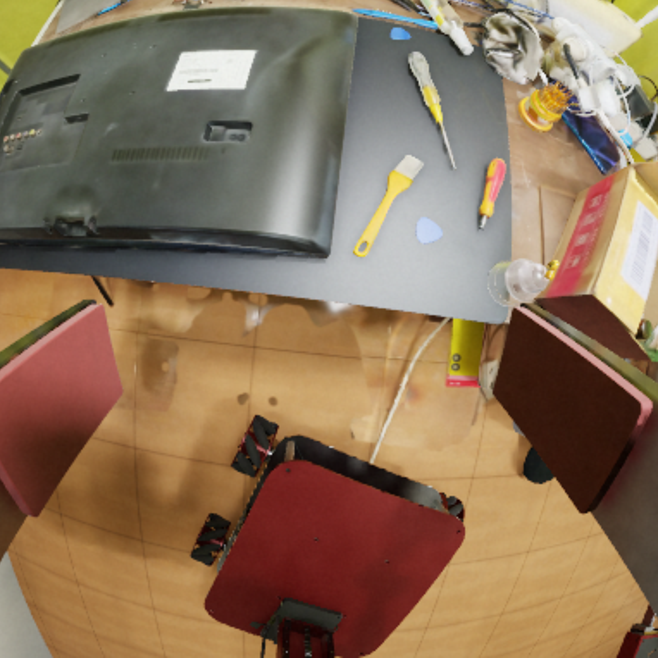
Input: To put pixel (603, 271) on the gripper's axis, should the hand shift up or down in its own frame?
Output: Move the gripper down.
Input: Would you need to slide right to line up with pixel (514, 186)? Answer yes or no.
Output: Yes.
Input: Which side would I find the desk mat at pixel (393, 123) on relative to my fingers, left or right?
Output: Right for the desk mat at pixel (393, 123).
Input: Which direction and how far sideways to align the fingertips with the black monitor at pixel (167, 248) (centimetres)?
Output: About 14.6 cm left, I think.
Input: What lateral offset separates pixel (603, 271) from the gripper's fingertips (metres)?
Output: Approximately 0.277 m right.
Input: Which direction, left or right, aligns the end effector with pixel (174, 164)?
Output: The answer is left.
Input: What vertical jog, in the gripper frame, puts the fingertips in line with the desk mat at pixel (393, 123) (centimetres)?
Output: It's 11.6 cm up in the gripper's frame.
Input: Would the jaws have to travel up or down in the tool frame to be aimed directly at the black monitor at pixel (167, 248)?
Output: Move the gripper down.
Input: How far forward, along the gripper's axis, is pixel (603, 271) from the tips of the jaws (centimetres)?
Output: About 18.2 cm.
